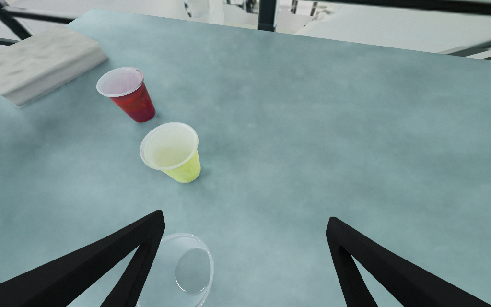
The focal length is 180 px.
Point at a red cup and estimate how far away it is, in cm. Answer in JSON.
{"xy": [138, 104], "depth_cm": 31.5}
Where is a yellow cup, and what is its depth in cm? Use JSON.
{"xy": [181, 163], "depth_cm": 21.7}
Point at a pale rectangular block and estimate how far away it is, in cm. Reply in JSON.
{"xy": [71, 54], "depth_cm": 40.8}
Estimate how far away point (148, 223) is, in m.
0.091
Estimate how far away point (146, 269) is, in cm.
9.2
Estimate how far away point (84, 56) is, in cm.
42.6
